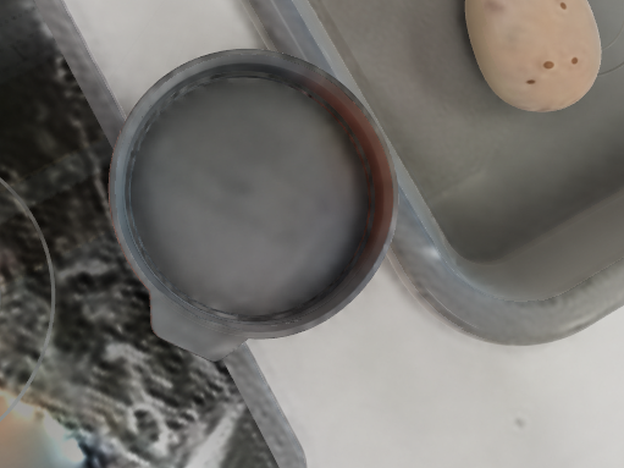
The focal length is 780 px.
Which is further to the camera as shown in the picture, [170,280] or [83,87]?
[83,87]

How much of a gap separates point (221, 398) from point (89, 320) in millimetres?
43

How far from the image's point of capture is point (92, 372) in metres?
0.219

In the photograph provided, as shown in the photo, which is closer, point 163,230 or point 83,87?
point 163,230

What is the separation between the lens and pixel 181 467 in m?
0.222

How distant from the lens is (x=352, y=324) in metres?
0.235

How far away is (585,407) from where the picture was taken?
0.800 feet

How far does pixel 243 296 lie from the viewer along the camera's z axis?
7.07 inches

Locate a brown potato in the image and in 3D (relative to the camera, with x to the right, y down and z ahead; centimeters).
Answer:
[556, 61], at (8.2, -5.9, 27.0)

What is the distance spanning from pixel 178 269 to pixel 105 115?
0.070 metres

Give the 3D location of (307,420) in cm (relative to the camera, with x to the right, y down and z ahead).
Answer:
(-0.2, 5.3, 23.2)

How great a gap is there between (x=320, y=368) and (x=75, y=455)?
7.3 centimetres

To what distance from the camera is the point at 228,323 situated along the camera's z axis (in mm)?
172

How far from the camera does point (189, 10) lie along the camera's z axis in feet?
0.763

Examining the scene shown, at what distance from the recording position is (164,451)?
221 millimetres

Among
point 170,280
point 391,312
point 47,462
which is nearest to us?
point 170,280

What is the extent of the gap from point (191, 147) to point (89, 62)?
0.215ft

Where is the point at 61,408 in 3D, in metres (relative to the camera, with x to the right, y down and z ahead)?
(-0.071, 0.049, 0.218)
